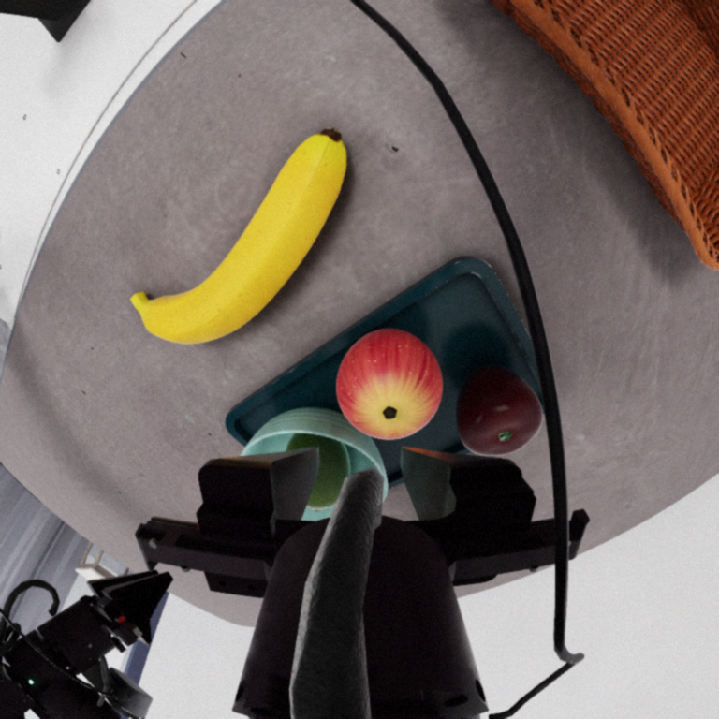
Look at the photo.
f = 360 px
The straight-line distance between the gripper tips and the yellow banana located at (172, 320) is 0.155 m.
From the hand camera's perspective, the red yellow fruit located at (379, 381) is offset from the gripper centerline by 0.039 m up.
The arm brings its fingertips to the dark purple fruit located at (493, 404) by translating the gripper 0.086 m to the right, 0.020 m up and 0.022 m forward.
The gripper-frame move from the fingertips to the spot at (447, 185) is 0.056 m to the right, 0.159 m up and 0.036 m forward.
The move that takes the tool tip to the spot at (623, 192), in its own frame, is 0.190 m to the right, 0.171 m up and 0.023 m forward.
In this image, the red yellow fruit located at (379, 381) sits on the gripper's right.
